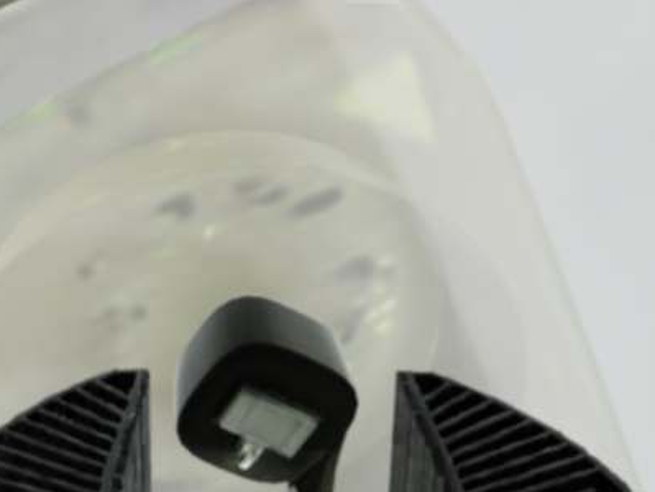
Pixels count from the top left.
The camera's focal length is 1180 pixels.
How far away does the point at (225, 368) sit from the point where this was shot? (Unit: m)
0.207 m.

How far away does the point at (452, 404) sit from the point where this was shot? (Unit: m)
0.185 m.

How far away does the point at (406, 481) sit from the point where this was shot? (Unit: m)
0.187 m.

